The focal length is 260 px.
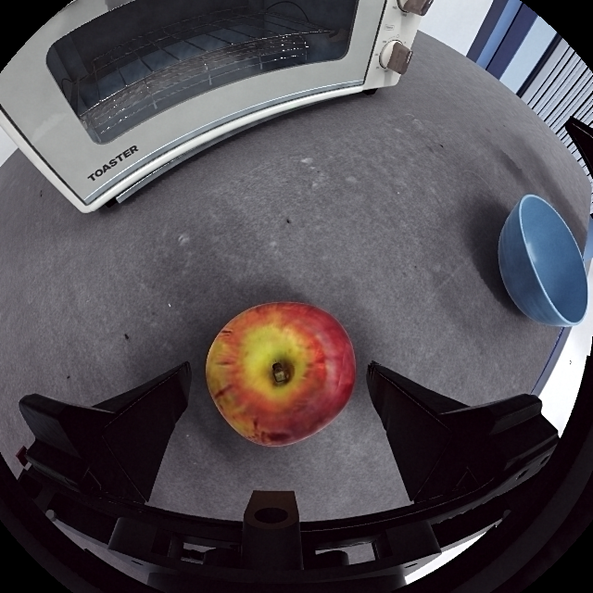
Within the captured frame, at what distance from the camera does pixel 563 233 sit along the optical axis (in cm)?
14.9

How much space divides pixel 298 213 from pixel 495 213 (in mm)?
213

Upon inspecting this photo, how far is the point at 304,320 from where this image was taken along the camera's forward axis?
0.355 ft

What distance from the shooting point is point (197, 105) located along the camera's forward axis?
0.140 metres

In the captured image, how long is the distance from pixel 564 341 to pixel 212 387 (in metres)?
0.339

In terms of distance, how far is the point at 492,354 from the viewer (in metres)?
0.165

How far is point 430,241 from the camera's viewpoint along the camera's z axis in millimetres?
188

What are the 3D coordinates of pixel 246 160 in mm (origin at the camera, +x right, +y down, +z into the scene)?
(-43, -119, 199)

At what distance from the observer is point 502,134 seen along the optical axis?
0.864 feet

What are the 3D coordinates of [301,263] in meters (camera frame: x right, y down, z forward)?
(0.004, -0.023, 0.175)

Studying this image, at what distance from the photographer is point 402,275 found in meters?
0.177

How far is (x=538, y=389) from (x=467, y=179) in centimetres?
23.2

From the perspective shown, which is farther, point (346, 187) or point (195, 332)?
point (346, 187)

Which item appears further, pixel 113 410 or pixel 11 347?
pixel 11 347

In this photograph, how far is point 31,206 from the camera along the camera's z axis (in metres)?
0.181

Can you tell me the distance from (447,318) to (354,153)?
167 millimetres

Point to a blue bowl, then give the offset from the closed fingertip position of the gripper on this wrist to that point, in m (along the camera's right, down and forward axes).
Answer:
[551,258], offset (0.275, -0.078, 0.045)

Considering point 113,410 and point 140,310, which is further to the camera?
point 140,310

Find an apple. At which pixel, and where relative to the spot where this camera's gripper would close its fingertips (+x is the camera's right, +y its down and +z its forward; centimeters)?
(303, 372), offset (1.3, -0.9, -2.6)
